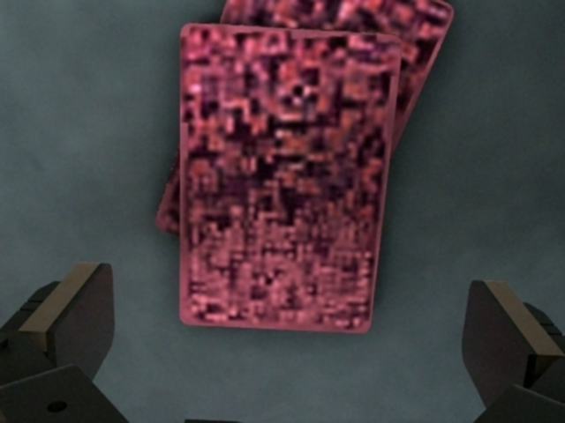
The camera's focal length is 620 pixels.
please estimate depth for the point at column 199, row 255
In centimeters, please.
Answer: The range from the camera to the point at column 199, row 255 is 18.6 centimetres.
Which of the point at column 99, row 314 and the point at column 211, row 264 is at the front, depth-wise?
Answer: Looking at the point at column 99, row 314 and the point at column 211, row 264, what sits nearer the lens is the point at column 99, row 314.
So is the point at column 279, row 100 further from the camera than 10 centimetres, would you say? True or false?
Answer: true
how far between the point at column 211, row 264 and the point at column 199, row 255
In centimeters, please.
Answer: The real-world distance between the point at column 211, row 264 and the point at column 199, row 255 is approximately 0.5 centimetres.
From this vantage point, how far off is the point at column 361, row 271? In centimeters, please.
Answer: The photo places the point at column 361, row 271 at a depth of 18.8 centimetres.
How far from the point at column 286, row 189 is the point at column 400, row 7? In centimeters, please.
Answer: The Euclidean distance from the point at column 400, row 7 to the point at column 286, row 189 measures 5.9 centimetres.
